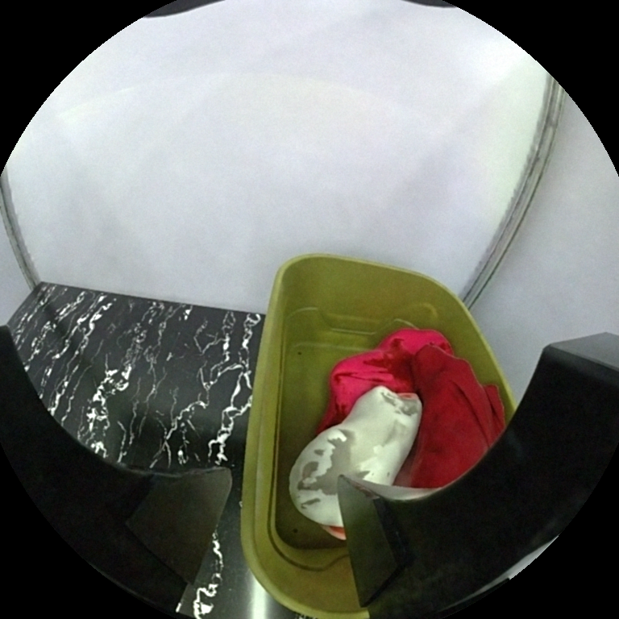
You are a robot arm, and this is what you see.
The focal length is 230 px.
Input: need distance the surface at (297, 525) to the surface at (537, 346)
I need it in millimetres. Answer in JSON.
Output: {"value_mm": 458}
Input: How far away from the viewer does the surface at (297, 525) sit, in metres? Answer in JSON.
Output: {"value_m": 0.193}
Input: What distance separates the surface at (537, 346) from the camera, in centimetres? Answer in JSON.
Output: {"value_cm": 26.0}
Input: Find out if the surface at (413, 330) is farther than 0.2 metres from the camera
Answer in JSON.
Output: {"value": true}
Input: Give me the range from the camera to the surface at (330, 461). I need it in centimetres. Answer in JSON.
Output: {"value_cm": 15.0}
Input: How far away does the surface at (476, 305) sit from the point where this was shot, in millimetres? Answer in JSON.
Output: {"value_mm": 434}
